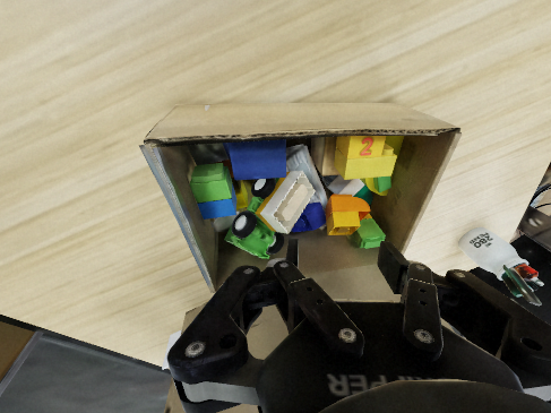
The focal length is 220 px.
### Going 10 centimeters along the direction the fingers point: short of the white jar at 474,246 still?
yes

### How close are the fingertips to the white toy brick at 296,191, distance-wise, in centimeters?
approximately 9.2 centimeters

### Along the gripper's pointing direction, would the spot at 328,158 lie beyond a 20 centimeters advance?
no

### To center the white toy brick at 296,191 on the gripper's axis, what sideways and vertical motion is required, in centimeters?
3.5 centimeters to the left; 2.9 centimeters up

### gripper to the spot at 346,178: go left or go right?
right

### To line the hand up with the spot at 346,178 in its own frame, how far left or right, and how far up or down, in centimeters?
1.2 centimeters to the right; 4.8 centimeters up

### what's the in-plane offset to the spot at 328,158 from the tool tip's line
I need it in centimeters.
0.2 centimeters to the left; 6.3 centimeters up

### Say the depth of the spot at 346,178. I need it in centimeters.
approximately 19.6 centimeters

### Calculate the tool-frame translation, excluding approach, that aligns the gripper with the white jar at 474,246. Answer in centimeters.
30.9 centimeters to the right; 10.8 centimeters down

